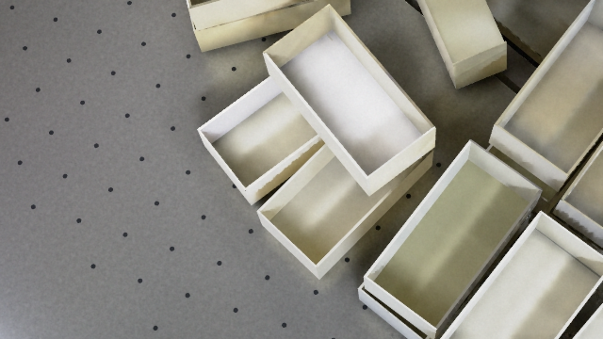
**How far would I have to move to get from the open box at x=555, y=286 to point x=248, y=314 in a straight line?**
approximately 0.28 m

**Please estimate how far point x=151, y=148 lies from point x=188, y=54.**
approximately 0.10 m

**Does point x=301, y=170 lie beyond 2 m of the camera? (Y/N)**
N

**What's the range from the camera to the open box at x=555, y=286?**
approximately 1.11 m

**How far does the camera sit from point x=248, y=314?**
approximately 1.18 m

